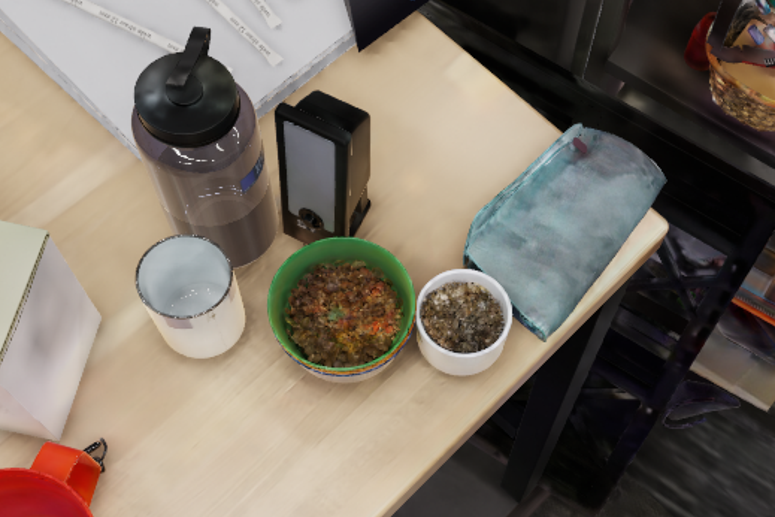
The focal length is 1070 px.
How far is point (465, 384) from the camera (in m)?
0.931
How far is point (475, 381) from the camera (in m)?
0.933
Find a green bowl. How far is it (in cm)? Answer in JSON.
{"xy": [368, 248], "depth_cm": 90.3}
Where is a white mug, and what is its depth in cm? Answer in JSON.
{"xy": [191, 302], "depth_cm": 91.7}
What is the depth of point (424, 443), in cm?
90.8
